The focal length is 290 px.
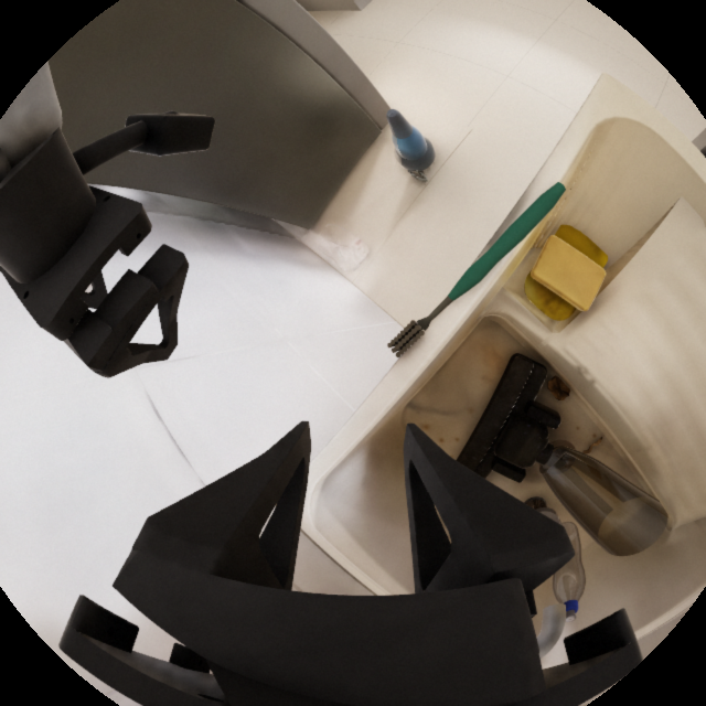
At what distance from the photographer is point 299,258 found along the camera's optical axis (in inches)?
40.92

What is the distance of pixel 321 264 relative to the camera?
1.147 meters

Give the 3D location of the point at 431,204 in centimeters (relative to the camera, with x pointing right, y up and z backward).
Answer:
(29.8, 56.1, -97.7)

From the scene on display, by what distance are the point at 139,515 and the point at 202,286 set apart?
0.461 metres

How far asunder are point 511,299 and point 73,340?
0.368m

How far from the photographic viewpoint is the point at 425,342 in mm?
211

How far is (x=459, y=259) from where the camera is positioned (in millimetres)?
970

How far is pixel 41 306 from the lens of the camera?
0.065m

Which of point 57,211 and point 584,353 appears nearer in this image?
point 57,211

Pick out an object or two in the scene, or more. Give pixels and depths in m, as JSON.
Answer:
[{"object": "smoky clear vacuum attachment", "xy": [573, 475], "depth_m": 0.321}, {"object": "large grey appliance", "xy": [296, 31], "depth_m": 0.429}, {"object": "crumpled wrapper", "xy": [330, 246], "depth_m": 1.188}, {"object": "yellow scrubber", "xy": [539, 295], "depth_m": 0.253}, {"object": "black vacuum floor nozzle", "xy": [513, 408], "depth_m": 0.407}]

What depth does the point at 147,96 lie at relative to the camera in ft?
1.182

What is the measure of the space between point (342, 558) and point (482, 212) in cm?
107.9

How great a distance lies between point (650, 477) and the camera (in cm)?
22.4

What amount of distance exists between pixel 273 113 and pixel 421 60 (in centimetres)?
85.3

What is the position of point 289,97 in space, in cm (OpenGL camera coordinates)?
(-19.2, 77.2, -62.8)

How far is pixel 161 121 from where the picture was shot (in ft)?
0.292

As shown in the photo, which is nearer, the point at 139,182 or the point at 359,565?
the point at 359,565

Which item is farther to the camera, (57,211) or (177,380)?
(177,380)
